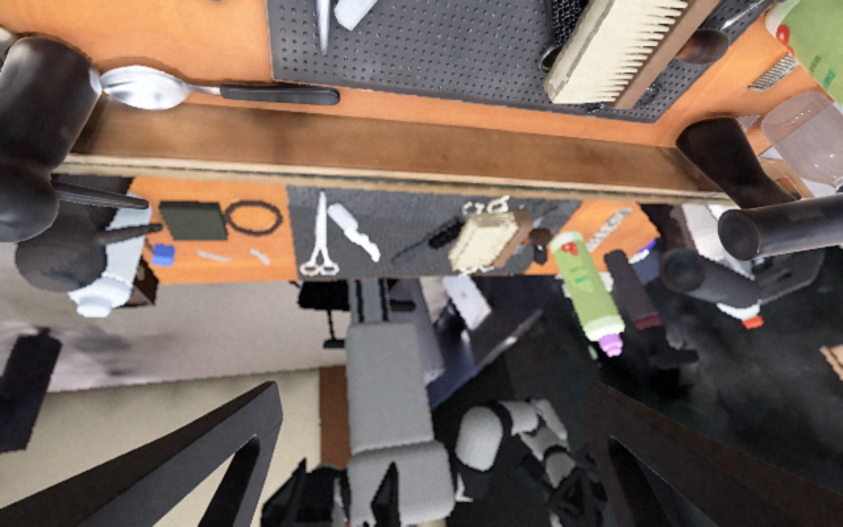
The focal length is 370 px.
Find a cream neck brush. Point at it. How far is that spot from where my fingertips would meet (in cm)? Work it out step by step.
Where the fingertips would meet: at (431, 398), depth ≈ 10.9 cm
Cream neck brush: at (599, 45), depth ≈ 28.2 cm
Ahead = object depth − fingertip depth = 28.2 − 10.9 = 17.3 cm
Right of the fingertips ≈ 13.3 cm
Down from the fingertips ≈ -20.5 cm
Straight-line distance = √(ahead² + right² + down²) = √(17.3² + 13.3² + (-20.5)²) = 29.9 cm
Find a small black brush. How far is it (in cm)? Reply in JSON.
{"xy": [564, 15], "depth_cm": 28.6}
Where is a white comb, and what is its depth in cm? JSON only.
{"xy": [769, 81], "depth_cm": 40.3}
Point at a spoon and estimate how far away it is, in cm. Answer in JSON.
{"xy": [150, 95], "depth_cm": 31.4}
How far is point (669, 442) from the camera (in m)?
0.072
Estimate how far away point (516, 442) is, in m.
0.262
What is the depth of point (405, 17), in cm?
29.1
